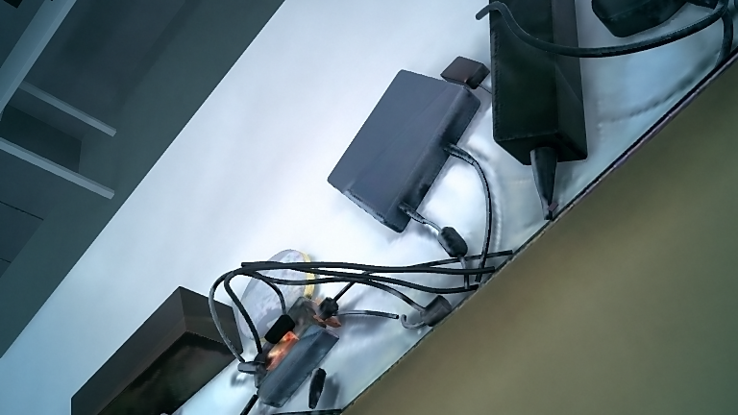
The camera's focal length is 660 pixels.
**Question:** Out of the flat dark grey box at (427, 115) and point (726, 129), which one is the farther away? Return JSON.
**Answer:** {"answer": "flat dark grey box at (427, 115)"}

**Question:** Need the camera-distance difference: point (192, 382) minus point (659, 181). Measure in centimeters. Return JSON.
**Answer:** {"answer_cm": 31.1}

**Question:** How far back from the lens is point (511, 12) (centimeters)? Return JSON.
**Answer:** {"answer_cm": 57.7}

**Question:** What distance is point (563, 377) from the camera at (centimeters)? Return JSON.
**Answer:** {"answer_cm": 42.8}

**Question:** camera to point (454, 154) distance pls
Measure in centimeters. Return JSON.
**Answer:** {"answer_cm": 59.9}

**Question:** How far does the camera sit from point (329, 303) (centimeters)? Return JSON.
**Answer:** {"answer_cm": 61.7}

